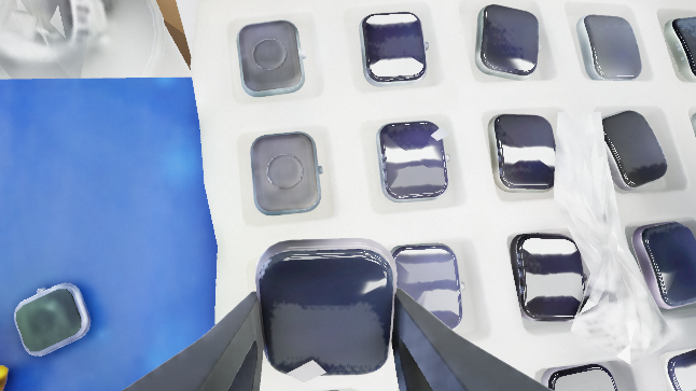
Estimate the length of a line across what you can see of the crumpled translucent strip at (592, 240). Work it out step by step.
Physical size ≈ 13.4 cm
Endpoints: (557, 133), (632, 363)
Apparent size = √((632 − 557)² + (363 − 133)²) = 242 px
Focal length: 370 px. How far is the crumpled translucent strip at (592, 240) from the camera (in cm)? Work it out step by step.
Depth = focal length × physical size / apparent size = 370 × 13.4 / 242 = 20.5 cm
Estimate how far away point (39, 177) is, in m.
0.265
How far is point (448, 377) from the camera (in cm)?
6.5
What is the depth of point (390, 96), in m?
0.223
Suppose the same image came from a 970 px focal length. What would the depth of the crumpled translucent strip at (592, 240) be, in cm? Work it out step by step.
Depth = focal length × physical size / apparent size = 970 × 13.4 / 242 = 53.7 cm
